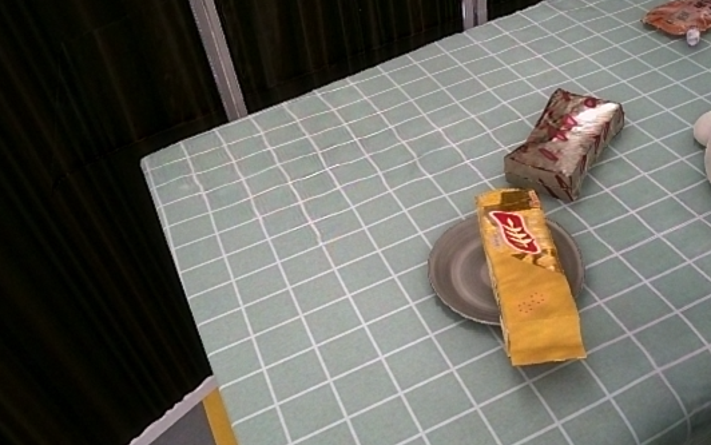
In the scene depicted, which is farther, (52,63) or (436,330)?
(52,63)

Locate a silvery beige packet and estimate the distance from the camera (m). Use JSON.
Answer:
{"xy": [545, 150], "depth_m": 0.685}

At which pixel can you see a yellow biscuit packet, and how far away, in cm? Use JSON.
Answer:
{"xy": [548, 300], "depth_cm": 51.3}

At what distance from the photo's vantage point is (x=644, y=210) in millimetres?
642

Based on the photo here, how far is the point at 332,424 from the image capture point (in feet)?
1.746

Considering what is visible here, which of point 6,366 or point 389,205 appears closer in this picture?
point 389,205

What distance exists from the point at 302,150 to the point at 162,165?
177mm

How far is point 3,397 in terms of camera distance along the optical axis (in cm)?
103.5

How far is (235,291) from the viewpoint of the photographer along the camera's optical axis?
654 mm

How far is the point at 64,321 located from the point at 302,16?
60.2 cm

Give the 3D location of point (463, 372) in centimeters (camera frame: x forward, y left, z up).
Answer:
(54.6, -8.8, -12.2)

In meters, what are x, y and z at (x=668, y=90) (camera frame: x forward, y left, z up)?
(0.777, -0.375, 0.158)

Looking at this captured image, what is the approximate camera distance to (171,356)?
124.4 centimetres

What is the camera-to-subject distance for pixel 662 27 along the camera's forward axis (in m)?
0.865

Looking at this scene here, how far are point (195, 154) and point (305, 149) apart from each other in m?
0.141

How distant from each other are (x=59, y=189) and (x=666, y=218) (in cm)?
78.8

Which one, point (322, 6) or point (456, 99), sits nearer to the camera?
point (456, 99)

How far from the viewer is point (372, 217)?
2.296 ft

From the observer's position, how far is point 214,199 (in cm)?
76.5
